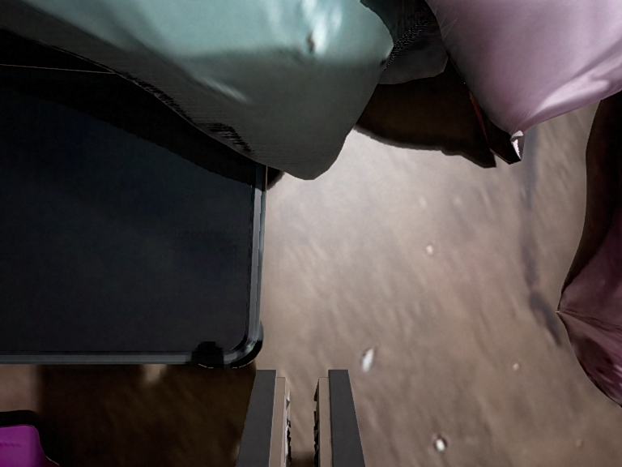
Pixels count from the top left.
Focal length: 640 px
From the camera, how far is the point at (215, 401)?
0.200 m

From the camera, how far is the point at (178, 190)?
0.177 m

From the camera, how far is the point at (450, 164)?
0.206 m

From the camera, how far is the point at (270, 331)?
0.201 m

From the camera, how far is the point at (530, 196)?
0.212 m

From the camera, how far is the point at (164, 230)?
0.177 m

